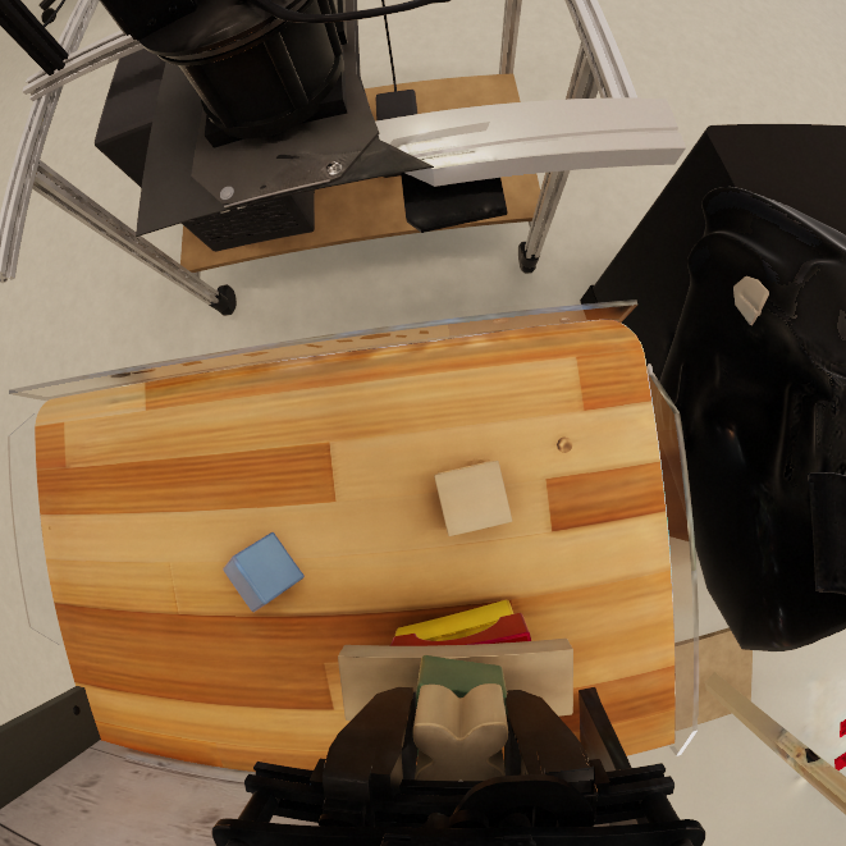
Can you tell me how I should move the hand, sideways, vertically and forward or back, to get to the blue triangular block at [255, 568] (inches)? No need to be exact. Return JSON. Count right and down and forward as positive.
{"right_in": -4, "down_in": -1, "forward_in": 4}
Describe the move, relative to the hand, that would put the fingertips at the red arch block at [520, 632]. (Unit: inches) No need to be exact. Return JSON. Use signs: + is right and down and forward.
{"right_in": 1, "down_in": 0, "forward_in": 2}
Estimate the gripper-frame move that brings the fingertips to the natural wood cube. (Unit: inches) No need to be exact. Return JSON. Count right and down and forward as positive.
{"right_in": 0, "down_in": -2, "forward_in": 3}
